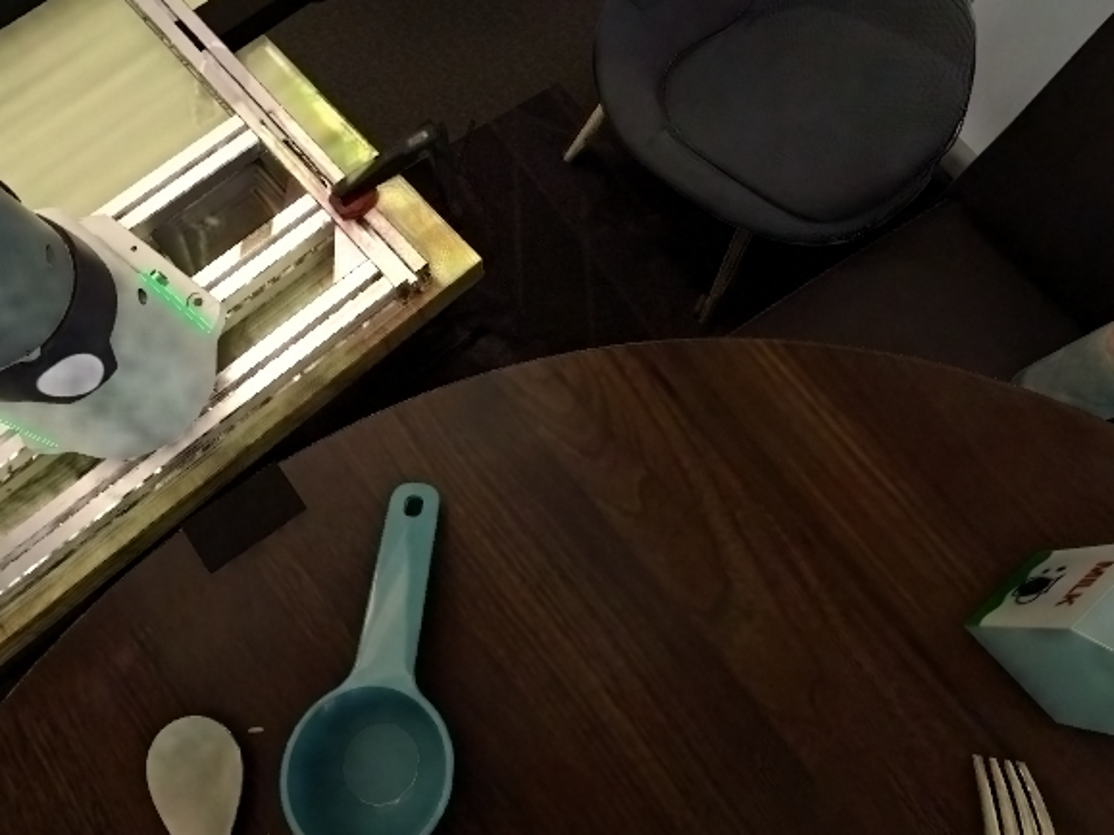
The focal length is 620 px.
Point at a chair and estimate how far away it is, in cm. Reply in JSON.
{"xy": [803, 10], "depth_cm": 109.6}
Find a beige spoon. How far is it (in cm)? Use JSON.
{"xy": [179, 760], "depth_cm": 25.2}
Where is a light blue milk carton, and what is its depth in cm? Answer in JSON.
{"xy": [1111, 674], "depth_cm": 21.2}
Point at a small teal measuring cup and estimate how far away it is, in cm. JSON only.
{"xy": [379, 733], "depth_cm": 25.4}
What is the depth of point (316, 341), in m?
0.524
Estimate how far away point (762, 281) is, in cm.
148.8
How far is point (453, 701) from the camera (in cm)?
26.1
